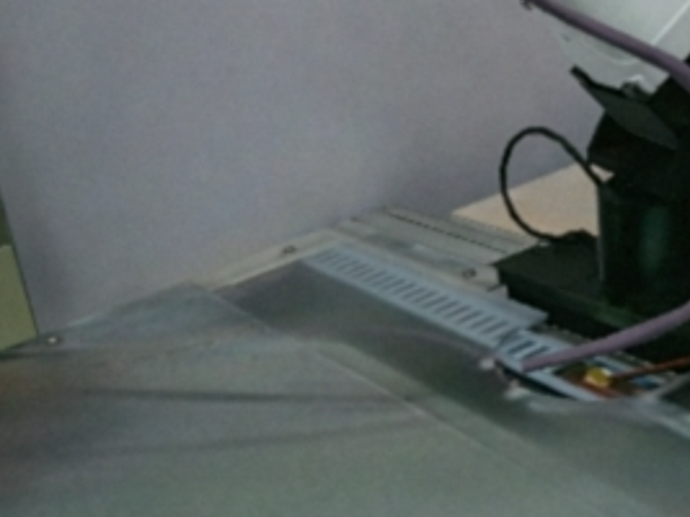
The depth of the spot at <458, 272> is sixty-eight centimetres.
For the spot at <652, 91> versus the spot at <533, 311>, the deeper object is the spot at <533, 311>.
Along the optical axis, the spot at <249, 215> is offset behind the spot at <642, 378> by twenty-five centimetres.
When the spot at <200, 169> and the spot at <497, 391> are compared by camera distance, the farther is the spot at <200, 169>.
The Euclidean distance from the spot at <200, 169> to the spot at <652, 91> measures thirty-six centimetres.
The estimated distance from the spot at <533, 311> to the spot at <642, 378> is nine centimetres.
